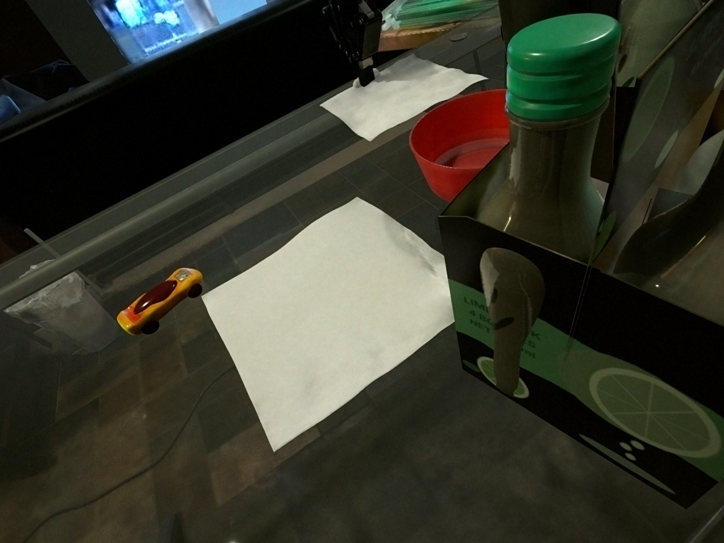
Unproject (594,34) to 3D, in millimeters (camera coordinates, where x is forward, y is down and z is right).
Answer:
(87, -55, 54)

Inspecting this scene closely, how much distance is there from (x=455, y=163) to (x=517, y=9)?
0.746 feet

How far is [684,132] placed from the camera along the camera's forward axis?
0.410 feet

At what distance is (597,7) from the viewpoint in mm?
129

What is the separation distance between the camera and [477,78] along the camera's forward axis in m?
0.46

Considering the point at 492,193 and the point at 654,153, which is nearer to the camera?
the point at 654,153

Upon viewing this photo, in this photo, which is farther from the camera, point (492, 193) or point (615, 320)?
point (492, 193)

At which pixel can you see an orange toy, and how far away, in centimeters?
(155, 305), 30.1 centimeters

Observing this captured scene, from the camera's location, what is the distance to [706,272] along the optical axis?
3.82 inches

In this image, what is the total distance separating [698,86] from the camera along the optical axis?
11.3 centimetres

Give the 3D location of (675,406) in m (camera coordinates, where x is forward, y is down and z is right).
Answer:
(0.120, 0.043, 0.100)

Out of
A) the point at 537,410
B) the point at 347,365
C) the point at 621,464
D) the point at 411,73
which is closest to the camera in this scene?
the point at 621,464

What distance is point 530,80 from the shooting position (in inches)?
3.69

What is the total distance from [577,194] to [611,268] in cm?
3.5

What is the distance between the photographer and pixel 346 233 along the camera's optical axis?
0.32 metres

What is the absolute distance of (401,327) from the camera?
24.2 cm

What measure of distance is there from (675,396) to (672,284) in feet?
0.13

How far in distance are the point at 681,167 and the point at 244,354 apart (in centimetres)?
26.0

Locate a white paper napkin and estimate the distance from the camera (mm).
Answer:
(380,104), 480 mm
